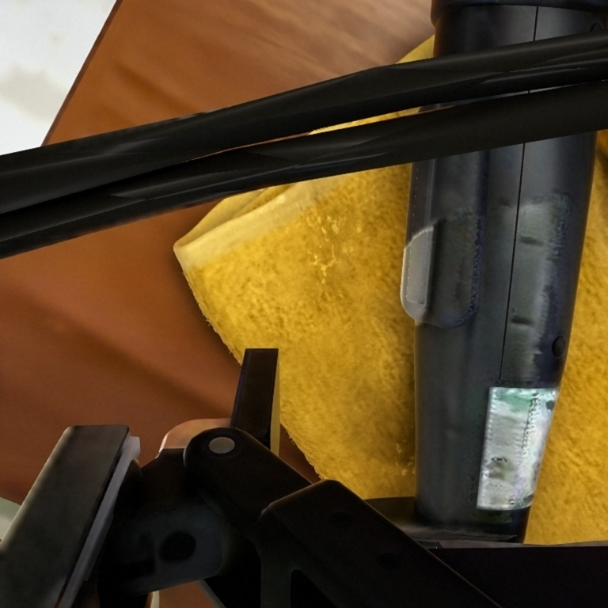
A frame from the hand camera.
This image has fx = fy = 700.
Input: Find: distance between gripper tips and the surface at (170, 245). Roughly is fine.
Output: about 5 inches
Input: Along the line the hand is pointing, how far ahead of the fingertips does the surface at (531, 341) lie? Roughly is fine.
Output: about 1 inch
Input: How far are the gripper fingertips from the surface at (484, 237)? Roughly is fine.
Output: about 2 inches
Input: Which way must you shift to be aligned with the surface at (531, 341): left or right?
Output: right
